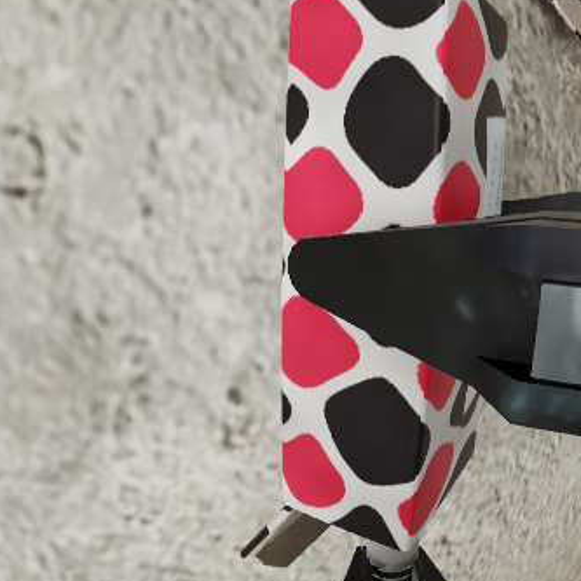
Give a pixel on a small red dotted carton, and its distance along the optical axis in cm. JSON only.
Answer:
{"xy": [410, 119], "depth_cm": 6.0}

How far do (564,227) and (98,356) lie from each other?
3.78 inches

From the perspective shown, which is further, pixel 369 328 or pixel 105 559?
pixel 105 559

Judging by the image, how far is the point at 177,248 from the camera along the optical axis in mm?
114

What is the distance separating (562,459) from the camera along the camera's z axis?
23.4 centimetres

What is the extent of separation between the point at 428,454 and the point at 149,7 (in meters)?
0.10

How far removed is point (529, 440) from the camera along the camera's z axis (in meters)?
0.21

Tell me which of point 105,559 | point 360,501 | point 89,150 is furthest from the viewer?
point 105,559

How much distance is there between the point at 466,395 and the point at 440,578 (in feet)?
0.12

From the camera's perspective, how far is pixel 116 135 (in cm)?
10.1

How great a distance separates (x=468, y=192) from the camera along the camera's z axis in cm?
6.9

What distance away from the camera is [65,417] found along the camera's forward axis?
0.11m

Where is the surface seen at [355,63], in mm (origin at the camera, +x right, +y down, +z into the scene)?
(8, -28, 62)

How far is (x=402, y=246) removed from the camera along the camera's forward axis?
0.195 feet

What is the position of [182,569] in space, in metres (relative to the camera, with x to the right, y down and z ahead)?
(-0.031, 0.078, 0.134)

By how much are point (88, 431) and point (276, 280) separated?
5.7cm

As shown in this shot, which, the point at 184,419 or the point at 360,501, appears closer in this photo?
the point at 360,501

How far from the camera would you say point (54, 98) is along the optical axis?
0.09 m
